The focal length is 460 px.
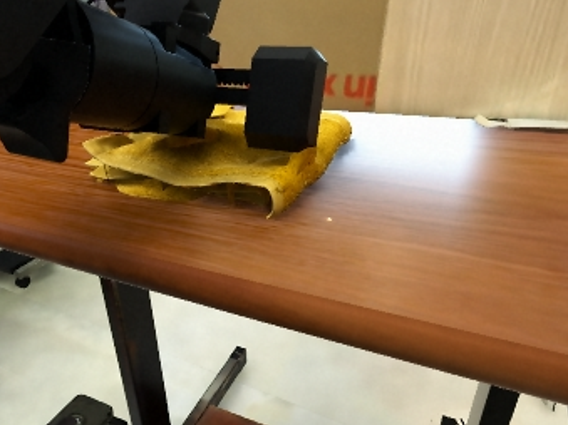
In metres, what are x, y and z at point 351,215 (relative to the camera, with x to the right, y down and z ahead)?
(0.038, 0.002, 0.275)

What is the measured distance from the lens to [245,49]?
21.97 inches

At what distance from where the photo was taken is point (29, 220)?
26.9cm

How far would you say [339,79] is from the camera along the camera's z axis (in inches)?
20.72

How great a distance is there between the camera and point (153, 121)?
9.90 inches

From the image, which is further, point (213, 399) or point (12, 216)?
point (213, 399)

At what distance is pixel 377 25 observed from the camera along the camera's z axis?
0.501 meters

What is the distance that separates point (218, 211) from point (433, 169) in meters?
0.163

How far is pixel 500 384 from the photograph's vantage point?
0.595ft

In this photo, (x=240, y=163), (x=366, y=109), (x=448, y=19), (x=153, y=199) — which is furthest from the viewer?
(x=366, y=109)

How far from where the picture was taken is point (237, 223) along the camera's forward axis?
26.5 cm

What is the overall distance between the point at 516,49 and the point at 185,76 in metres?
0.342

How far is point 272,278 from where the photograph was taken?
0.213 meters

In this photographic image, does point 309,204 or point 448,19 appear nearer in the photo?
point 309,204

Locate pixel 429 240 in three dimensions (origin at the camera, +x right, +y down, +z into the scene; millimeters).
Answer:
(75, 15, 248)

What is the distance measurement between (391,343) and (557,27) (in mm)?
387

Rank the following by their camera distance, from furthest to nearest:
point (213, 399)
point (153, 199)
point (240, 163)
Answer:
1. point (213, 399)
2. point (240, 163)
3. point (153, 199)

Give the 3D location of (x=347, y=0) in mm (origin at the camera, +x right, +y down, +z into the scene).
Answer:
(65, -225, 507)

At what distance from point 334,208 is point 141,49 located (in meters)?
0.141

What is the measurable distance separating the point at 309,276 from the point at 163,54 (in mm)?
140

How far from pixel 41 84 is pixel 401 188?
0.729ft

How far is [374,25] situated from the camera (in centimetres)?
50.3

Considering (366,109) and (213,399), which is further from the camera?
(213,399)
